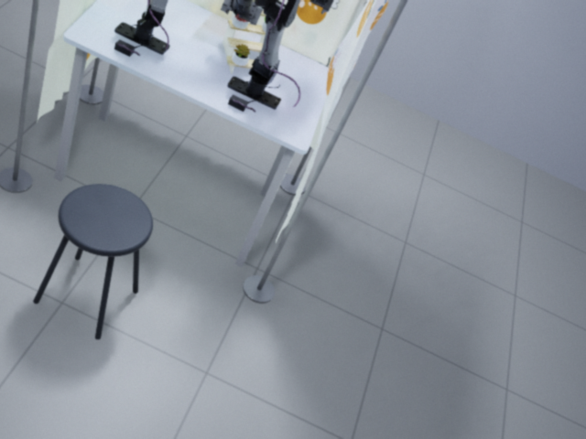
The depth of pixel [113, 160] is 3.4 m.
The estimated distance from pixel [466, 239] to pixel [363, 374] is 1.2 m.
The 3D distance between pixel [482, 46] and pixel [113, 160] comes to 2.2 m.
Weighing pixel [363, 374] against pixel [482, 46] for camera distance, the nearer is pixel [363, 374].
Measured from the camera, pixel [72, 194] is 2.5 m away.
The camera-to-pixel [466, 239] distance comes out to 3.9 m.
